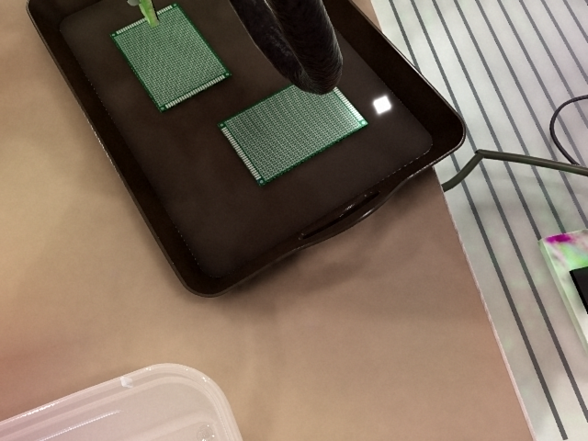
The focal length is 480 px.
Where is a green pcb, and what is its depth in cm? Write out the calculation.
Pixel: (286, 132)
Edge pixels: (238, 155), (343, 94)
Span in pixels = √((343 - 238)² + (155 - 94)²) = 121 px
Actual span ≈ 12.0 cm
Distance = focal length · actual span / span in pixels = 480 · 12.0 / 121 = 47.6 cm
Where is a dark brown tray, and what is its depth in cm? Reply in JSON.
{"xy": [231, 217], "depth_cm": 42.9}
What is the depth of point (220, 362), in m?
0.384
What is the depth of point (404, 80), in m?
0.465
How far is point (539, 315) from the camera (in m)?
0.529
